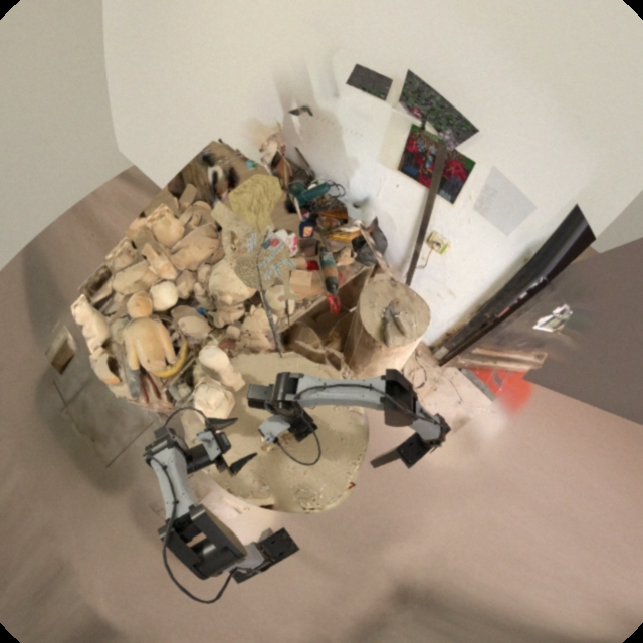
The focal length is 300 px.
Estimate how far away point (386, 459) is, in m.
1.18
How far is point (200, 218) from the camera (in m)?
1.30
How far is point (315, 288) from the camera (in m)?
1.18
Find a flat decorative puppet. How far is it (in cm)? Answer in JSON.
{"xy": [267, 262], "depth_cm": 76.5}
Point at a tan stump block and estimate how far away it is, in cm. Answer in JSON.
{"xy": [379, 294], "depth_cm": 125.5}
